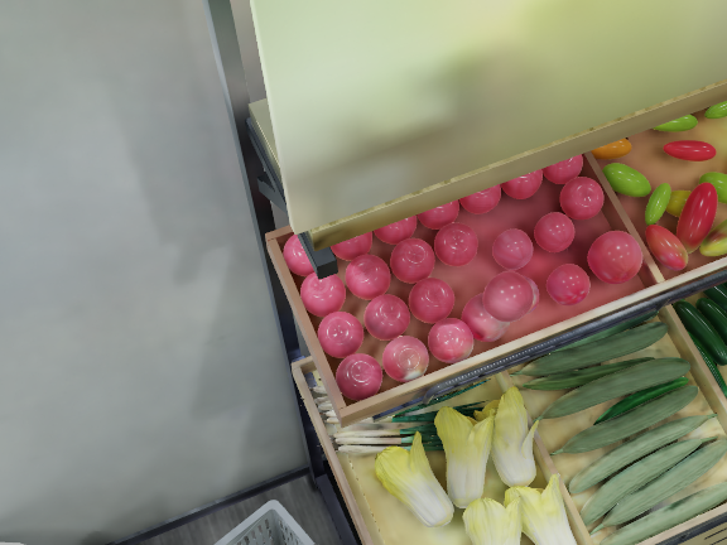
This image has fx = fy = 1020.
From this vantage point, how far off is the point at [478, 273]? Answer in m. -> 1.78 m
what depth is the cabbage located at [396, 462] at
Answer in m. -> 1.98 m
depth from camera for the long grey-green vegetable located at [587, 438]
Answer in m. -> 2.06 m
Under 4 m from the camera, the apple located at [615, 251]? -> yes
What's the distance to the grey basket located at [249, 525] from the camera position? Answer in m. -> 1.86 m
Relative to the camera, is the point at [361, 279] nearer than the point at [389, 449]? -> yes
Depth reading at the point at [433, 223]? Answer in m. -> 1.77 m
